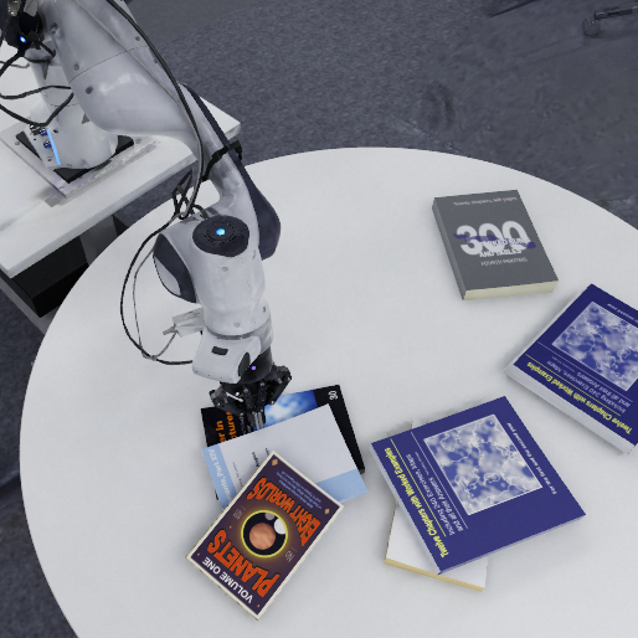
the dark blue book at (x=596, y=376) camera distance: 117.6cm
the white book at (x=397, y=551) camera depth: 99.5cm
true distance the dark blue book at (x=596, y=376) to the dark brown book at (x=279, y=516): 54.4cm
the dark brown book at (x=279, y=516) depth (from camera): 99.4cm
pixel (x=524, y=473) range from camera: 106.8cm
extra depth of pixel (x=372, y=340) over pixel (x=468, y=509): 22.0cm
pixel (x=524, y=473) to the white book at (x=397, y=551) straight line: 22.0cm
